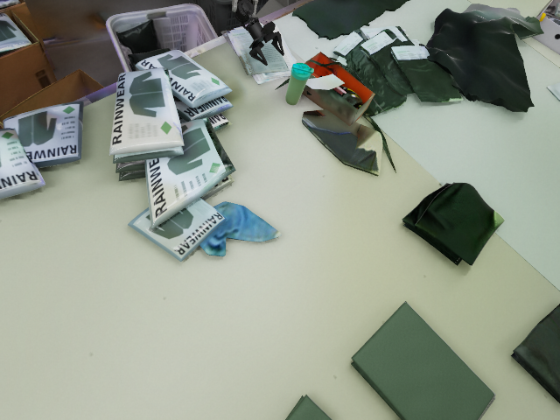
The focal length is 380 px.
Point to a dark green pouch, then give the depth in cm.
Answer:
[437, 89], 179.1 cm

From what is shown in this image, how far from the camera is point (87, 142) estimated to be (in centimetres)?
137.3

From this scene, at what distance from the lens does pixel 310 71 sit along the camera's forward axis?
4.794ft

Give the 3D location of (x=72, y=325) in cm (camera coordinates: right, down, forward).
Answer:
(-59.6, 33.2, 109.5)

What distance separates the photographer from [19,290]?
1113 mm

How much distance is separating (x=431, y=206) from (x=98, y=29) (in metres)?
2.624

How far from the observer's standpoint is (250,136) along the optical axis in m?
1.511

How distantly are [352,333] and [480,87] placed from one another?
4.383 ft

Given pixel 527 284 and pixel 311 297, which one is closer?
pixel 311 297

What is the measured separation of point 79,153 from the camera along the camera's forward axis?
4.212 ft

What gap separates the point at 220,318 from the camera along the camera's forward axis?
1.174 m

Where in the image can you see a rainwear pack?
(168, 189)

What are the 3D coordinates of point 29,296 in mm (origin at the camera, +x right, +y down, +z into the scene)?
(-729, 251, 1111)

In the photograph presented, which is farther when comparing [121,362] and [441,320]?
[441,320]

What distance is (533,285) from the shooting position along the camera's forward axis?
1.422m

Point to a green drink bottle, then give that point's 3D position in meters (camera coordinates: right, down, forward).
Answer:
(292, 90), at (0.051, -0.481, 1.537)

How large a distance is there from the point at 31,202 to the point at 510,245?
1728 mm

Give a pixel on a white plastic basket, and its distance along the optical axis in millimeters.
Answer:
(192, 23), 2480 millimeters

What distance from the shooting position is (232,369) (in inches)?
43.90

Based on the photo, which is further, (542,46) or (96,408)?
(542,46)

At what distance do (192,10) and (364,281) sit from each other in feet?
6.751
